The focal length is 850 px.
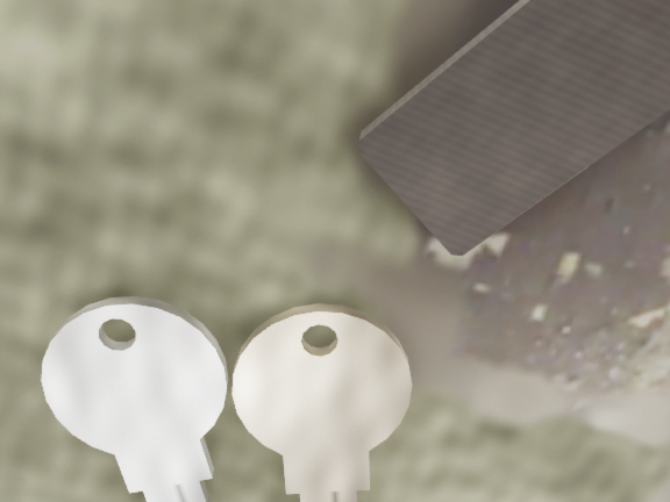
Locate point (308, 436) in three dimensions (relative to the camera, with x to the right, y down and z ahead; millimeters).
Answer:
(-4, 26, 121)

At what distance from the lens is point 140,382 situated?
117 mm

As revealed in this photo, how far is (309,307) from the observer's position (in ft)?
0.375

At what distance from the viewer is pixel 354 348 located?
11.5cm

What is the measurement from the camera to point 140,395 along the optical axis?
0.118 meters

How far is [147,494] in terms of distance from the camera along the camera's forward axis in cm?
12.5

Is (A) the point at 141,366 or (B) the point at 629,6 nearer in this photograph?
(B) the point at 629,6

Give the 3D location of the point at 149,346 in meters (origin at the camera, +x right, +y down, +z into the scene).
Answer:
(-0.025, 0.013, 0.115)

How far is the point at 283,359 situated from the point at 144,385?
1.9 centimetres

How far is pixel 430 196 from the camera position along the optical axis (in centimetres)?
10.4

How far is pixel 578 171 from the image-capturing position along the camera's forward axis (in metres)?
0.101

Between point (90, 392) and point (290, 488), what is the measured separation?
3.2 cm

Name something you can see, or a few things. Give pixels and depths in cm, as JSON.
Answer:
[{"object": "metal file", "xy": [496, 142], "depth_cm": 10.1}, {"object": "silver key", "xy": [114, 387], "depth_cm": 11.7}, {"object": "beige key", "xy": [330, 440], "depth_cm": 12.2}]

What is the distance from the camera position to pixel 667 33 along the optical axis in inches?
3.67

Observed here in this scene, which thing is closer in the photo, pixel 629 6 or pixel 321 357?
pixel 629 6

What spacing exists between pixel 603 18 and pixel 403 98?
2.4 centimetres

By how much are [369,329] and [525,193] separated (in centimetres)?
2.8
